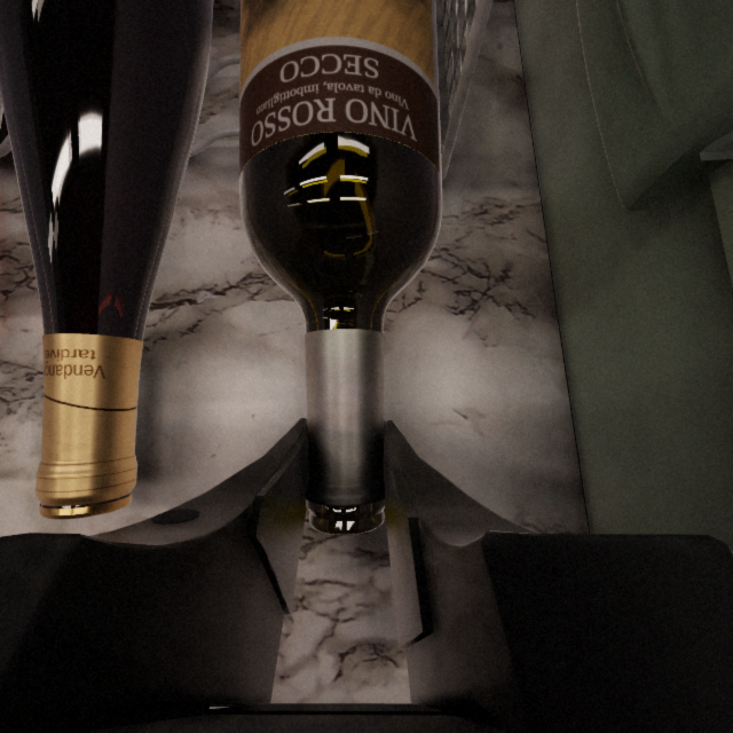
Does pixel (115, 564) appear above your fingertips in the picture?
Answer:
no
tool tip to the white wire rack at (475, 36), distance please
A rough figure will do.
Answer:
13 cm
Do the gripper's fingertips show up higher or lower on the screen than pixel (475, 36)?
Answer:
lower
